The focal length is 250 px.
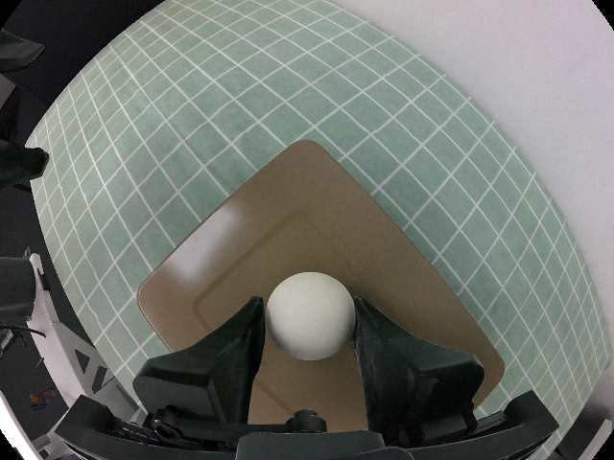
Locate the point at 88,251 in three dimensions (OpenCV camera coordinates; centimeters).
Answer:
(-28.1, 2.8, 23.9)

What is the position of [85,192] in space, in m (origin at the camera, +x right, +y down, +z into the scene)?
(-0.304, -0.052, 0.250)

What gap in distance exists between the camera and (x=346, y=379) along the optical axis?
0.450 feet

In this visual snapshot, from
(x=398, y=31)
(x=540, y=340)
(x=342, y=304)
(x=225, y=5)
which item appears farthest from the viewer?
(x=225, y=5)

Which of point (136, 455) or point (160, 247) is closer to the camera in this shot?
point (136, 455)

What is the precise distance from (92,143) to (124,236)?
17.0 centimetres

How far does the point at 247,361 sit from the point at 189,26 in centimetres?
47.4

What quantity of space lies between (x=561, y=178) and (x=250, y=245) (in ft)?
1.316

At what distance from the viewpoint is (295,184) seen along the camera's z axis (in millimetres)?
153

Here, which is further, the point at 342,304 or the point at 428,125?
the point at 428,125

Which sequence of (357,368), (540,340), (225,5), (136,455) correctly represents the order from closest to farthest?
1. (136,455)
2. (357,368)
3. (540,340)
4. (225,5)

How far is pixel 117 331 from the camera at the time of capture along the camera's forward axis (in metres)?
0.225

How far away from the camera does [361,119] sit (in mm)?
260

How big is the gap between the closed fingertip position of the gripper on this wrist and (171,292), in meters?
0.093

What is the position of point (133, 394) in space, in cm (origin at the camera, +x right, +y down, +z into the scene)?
(-21.5, 20.4, 21.3)

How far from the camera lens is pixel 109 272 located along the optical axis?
235mm

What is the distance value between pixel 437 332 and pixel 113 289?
0.328m

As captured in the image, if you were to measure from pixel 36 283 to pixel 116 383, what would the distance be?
28.4 cm

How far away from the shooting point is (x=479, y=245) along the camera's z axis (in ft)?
0.784

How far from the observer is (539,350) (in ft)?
0.710

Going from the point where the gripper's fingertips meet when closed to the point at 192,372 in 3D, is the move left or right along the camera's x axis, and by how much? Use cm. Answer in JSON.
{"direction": "left", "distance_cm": 2.7}

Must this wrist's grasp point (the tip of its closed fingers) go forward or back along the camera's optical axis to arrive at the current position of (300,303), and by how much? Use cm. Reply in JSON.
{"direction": "back", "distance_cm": 2.4}

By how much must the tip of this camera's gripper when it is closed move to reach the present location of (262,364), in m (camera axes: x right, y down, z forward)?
(-0.029, 0.043, 0.022)

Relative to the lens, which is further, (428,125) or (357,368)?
(428,125)

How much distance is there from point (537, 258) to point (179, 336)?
40.3 centimetres

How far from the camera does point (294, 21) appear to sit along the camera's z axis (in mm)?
288

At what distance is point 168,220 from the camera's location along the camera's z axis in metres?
0.243
